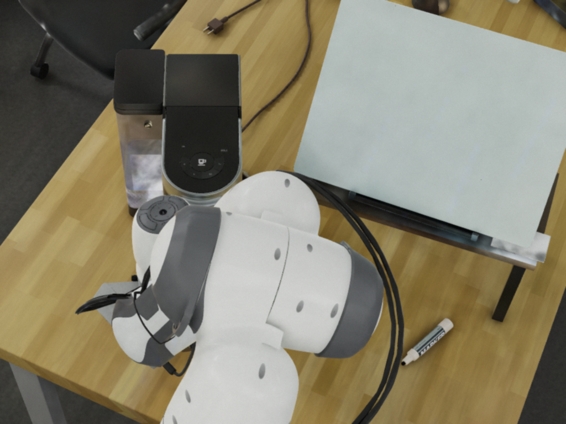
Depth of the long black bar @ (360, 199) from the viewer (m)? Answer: About 1.60 meters.
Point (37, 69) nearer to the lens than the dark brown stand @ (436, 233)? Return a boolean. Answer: False
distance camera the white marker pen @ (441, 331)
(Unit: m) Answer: About 1.68 meters.
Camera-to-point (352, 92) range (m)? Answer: About 1.58 meters.
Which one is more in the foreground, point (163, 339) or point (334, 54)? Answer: Point (163, 339).
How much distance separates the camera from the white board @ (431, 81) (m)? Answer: About 1.54 meters.
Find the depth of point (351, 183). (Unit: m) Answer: About 1.60 meters.
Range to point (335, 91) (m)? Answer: About 1.58 meters.
